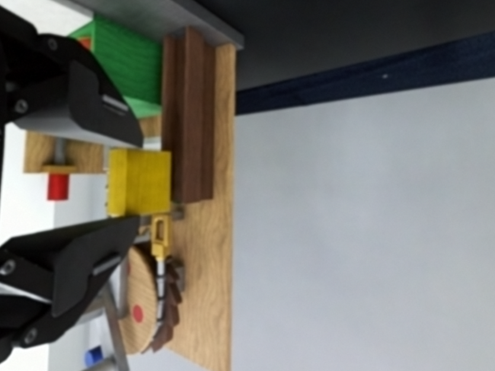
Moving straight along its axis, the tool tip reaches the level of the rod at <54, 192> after 6.4 cm.
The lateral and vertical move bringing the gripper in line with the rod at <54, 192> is 11.4 cm to the left and 1.2 cm down.
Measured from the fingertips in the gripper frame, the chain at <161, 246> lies 0.9 cm to the right, 4.9 cm down and 2.0 cm forward.
